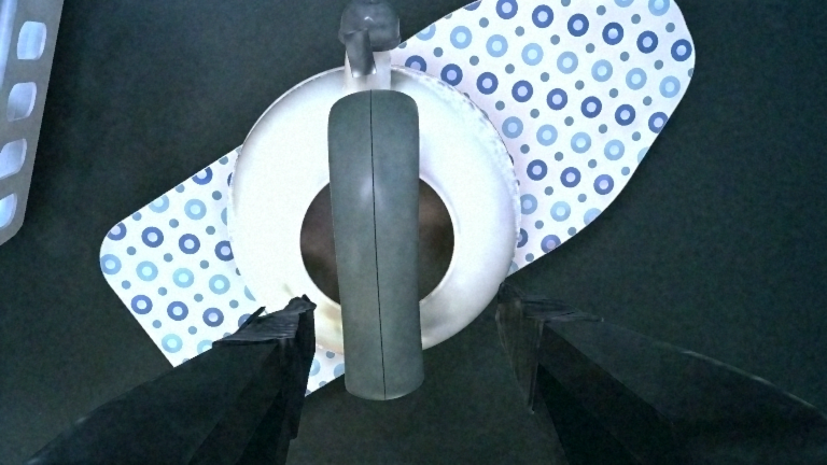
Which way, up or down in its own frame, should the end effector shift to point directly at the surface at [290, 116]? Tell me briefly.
It's up.
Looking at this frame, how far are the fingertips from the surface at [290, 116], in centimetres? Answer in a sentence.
The Euclidean distance from the gripper fingertips to the surface at [290, 116] is 10.4 cm.
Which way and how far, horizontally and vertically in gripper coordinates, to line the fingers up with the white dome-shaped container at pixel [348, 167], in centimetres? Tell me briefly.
Shift 1.3 cm left and 2.4 cm up.
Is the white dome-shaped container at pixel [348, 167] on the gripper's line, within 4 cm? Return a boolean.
True
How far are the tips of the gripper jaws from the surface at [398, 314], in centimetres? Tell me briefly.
The surface at [398, 314] sits 1.8 cm from the gripper's fingertips.
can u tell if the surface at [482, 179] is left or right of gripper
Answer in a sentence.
From the hand's current position, the surface at [482, 179] is to the right.
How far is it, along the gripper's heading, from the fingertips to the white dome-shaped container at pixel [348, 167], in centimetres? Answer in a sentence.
Counting only the direction the gripper points, the white dome-shaped container at pixel [348, 167] is ahead of the jaw tips by 2.7 cm.
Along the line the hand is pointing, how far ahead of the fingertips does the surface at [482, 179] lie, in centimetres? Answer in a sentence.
In the gripper's forward direction, the gap from the tips to the surface at [482, 179] measures 7.9 cm.
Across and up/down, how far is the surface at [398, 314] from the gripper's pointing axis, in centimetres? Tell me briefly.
Shift 0.1 cm left and 1.2 cm down.
